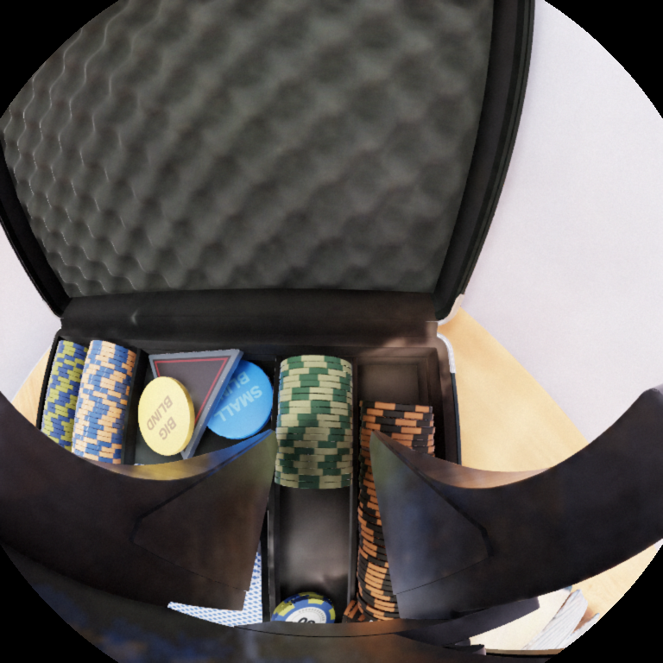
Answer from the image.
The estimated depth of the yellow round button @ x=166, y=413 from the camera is 5 in.
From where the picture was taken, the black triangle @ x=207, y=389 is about 6 in away.
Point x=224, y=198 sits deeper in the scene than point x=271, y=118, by 1 in.
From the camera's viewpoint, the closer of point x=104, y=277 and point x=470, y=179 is point x=470, y=179.
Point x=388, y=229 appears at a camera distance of 5 in.
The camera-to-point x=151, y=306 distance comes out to 6 in.
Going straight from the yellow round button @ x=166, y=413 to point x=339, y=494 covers 4 in.
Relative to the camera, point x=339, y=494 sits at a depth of 5 in.
